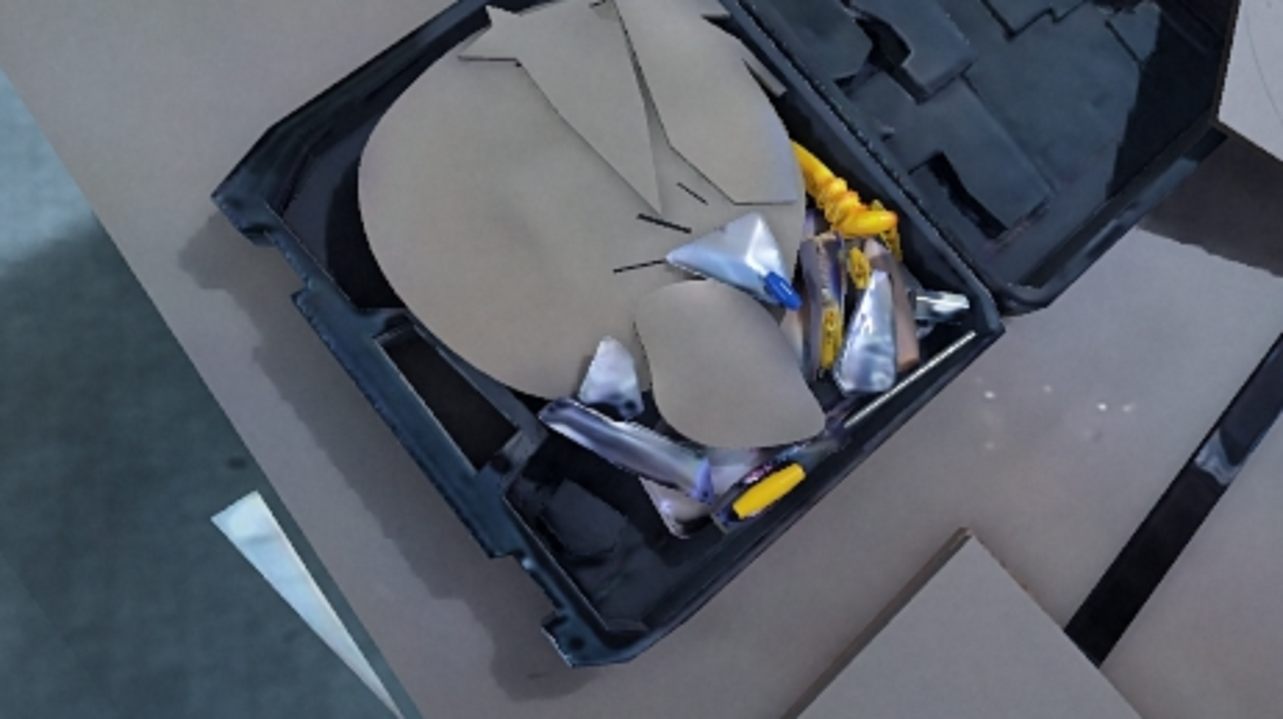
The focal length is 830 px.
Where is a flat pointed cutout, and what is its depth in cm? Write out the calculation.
Location: (731, 123)
Endpoints: (647, 90), (749, 50)
Size in pixels = √((749 - 647)² + (90 - 50)²) = 110 px
Actual size ≈ 6.6 cm
Depth = focal length · actual size / size in pixels = 830 · 6.6 / 110 = 49.8 cm
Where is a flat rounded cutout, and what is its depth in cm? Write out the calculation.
Location: (717, 381)
Endpoints: (678, 283), (757, 446)
Size in pixels = √((757 - 678)² + (446 - 283)²) = 181 px
Actual size ≈ 9.7 cm
Depth = focal length · actual size / size in pixels = 830 · 9.7 / 181 = 44.5 cm
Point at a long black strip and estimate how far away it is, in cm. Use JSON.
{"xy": [1273, 370], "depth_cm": 52.7}
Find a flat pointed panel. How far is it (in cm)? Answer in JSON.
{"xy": [584, 68], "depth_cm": 46.7}
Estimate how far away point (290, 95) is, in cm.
49.8
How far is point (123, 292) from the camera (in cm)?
125.8
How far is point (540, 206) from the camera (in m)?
0.452
